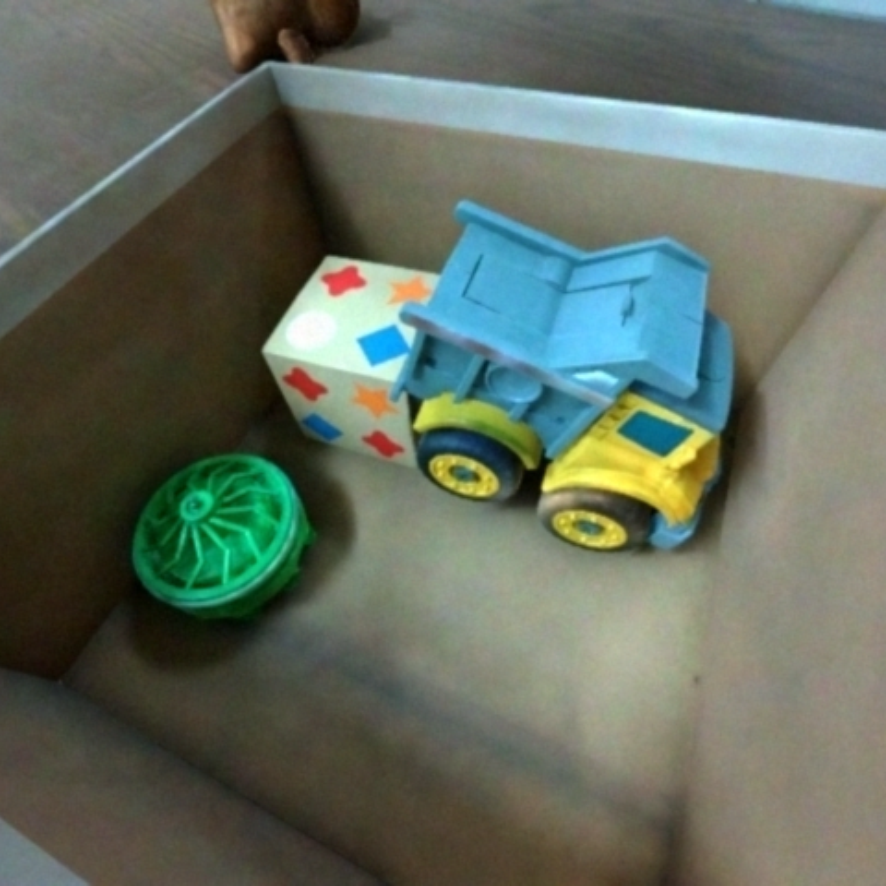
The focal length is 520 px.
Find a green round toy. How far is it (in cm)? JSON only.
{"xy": [194, 565], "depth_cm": 15.3}
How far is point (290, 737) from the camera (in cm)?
14.7
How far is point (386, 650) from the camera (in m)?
0.16
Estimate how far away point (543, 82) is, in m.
0.36
